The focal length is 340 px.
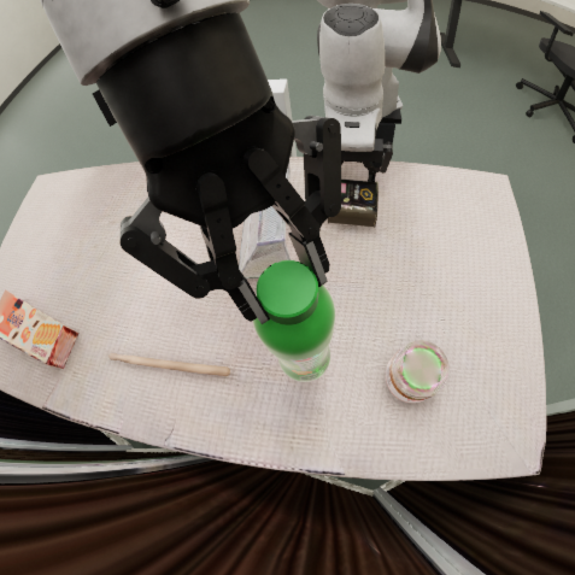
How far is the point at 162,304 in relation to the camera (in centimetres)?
59.5

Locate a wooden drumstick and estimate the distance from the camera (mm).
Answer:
(212,368), 521 mm

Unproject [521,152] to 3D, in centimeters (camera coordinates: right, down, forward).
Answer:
(132.3, -75.8, 150.3)

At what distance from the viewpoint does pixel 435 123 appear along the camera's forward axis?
1.634 metres

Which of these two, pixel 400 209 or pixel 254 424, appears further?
pixel 400 209

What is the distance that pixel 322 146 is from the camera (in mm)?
175

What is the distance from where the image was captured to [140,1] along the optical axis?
81 mm

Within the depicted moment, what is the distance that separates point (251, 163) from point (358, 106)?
338mm

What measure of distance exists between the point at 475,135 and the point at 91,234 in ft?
6.217

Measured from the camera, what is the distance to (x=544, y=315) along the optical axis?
1.137 m

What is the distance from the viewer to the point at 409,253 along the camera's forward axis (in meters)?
0.583

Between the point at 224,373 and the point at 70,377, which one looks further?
the point at 70,377

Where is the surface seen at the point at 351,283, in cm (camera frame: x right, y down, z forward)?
(10.8, -0.6, 57.2)

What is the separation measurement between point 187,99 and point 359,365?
18.49 inches

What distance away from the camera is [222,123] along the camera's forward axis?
0.408ft

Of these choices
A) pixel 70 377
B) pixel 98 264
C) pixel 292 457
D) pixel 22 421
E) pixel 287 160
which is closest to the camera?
pixel 287 160

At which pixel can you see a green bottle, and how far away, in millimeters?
[298,341], 238 millimeters

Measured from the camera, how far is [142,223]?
16.1 cm

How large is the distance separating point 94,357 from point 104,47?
602 mm
